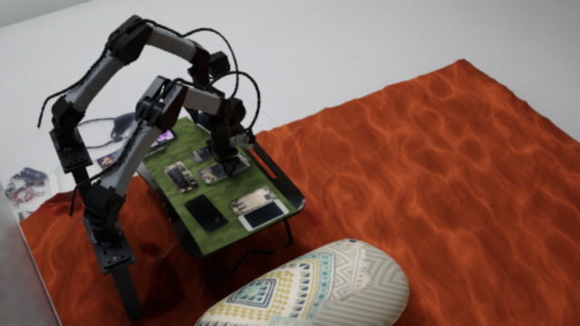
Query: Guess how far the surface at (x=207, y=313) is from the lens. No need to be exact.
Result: Approx. 5 feet
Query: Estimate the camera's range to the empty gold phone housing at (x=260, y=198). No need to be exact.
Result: Approx. 6 feet
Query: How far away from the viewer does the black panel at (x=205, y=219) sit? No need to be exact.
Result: Approx. 6 feet
